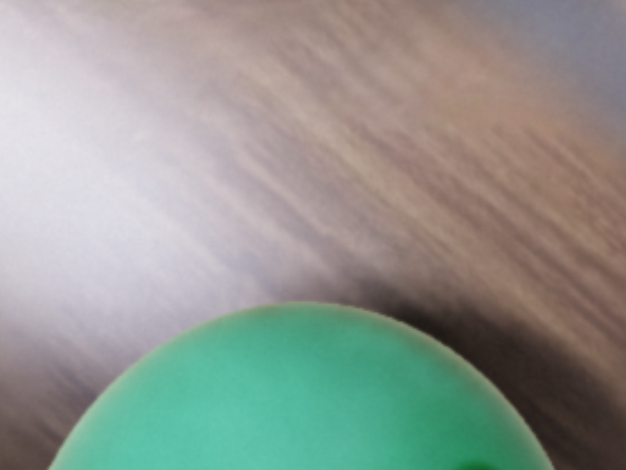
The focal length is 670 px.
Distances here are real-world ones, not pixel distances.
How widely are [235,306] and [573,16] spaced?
0.08 meters

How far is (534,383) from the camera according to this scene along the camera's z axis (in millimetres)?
125

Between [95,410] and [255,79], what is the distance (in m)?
0.07

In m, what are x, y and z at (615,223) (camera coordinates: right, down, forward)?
(0.055, -0.002, 0.123)

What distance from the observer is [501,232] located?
0.12 metres

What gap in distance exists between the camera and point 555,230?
123 millimetres

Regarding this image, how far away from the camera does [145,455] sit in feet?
0.22

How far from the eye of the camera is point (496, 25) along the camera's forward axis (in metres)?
0.12

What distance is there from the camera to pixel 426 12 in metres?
0.12

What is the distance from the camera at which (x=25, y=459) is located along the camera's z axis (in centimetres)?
12.5

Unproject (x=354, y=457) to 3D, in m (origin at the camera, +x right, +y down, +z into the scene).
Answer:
(0.004, 0.021, 0.065)

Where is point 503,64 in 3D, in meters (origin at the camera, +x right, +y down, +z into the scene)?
(0.034, -0.031, 0.120)

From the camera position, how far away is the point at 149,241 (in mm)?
122

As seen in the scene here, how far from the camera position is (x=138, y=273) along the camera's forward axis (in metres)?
0.12
